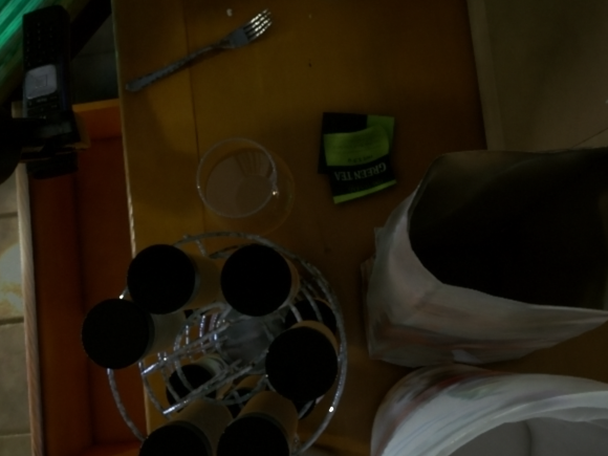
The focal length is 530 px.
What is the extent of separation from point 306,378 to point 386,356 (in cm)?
17.9

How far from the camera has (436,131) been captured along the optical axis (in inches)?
22.32

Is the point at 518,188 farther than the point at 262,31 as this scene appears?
No

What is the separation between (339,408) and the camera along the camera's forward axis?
54.0 centimetres

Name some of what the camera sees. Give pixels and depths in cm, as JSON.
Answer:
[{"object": "bag", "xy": [569, 268], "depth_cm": 41.0}, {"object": "spice rack", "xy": [237, 333], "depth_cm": 54.6}]

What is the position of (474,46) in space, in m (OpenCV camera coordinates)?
(0.178, -0.189, 0.569)

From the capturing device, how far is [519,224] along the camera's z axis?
0.48 m

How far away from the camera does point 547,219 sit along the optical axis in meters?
0.42

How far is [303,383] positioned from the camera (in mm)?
316

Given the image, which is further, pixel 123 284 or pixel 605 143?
pixel 123 284

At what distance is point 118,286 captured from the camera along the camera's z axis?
0.82 m

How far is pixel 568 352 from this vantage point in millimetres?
534

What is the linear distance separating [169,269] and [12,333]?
140.0cm

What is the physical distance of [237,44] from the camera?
0.59 meters

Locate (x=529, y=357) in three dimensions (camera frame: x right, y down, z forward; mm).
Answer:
(226, 131, 535)

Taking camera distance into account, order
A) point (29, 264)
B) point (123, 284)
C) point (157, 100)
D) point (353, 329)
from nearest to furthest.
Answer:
point (353, 329)
point (157, 100)
point (29, 264)
point (123, 284)

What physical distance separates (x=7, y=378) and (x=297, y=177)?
1.32m

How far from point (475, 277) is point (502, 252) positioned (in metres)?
0.04
